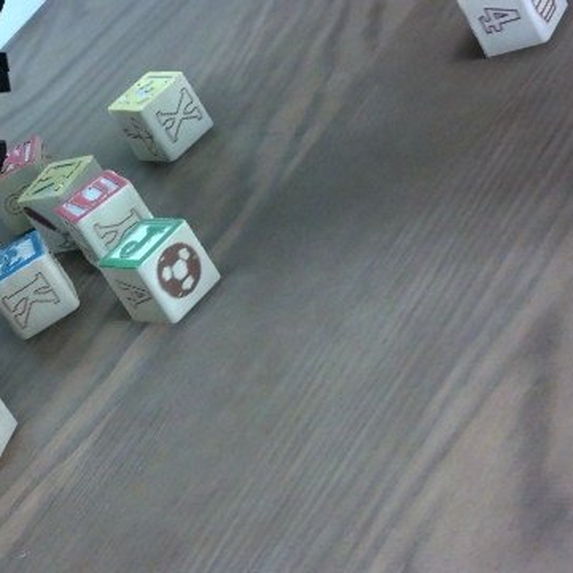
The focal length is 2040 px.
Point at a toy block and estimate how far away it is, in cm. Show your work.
Location: (32, 304)
Edge pixels: (4, 249), (54, 323)
Size in pixels = √((54 - 4)² + (323 - 249)²) = 89 px
Actual size ≈ 4.0 cm
Depth = focal length · actual size / size in pixels = 2040 · 4.0 / 89 = 91.7 cm
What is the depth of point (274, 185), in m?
0.865
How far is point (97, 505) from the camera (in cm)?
72.5
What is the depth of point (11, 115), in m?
1.120
